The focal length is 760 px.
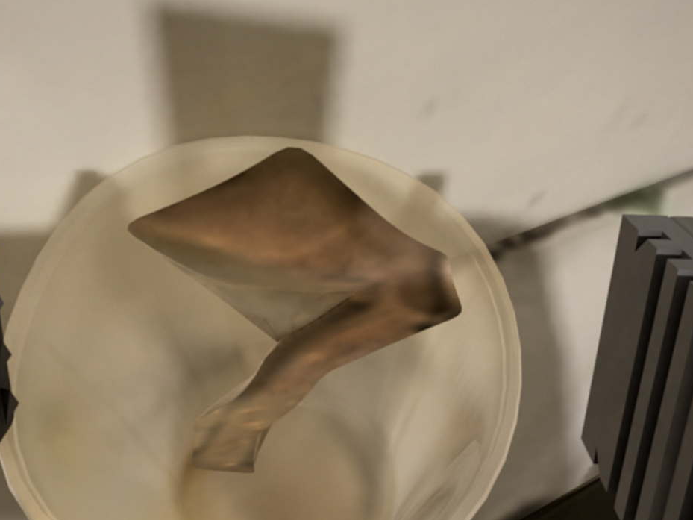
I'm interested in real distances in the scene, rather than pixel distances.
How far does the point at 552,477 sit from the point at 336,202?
123 mm

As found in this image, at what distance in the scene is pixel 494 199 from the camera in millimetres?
193

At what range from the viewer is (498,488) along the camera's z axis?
0.178 m

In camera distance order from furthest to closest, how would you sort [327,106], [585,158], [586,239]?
[586,239] > [585,158] > [327,106]

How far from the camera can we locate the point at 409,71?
0.453 ft

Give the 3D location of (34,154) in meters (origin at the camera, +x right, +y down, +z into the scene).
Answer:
(-0.048, -0.016, 0.117)

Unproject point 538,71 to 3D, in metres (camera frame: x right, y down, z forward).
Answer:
(0.039, -0.038, 0.155)

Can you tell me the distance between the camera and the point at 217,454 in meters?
0.161

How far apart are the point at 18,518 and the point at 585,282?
0.152 meters

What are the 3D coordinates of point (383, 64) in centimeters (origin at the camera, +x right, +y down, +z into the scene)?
(0.7, -3.4, 13.4)

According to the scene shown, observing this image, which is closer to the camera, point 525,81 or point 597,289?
point 525,81

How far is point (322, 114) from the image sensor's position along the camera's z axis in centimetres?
13.8

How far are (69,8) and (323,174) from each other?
46 millimetres

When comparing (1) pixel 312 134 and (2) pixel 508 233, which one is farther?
(2) pixel 508 233

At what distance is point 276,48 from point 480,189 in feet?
0.263

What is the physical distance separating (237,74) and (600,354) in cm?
7.5

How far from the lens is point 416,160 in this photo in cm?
16.3

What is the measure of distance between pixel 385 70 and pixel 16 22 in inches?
2.44

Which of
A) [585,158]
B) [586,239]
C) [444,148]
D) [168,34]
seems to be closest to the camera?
[168,34]

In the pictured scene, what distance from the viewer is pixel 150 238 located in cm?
9.0

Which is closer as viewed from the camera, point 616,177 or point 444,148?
point 444,148

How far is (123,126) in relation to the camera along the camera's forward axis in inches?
4.72

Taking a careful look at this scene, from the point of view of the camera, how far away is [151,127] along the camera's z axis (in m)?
0.123
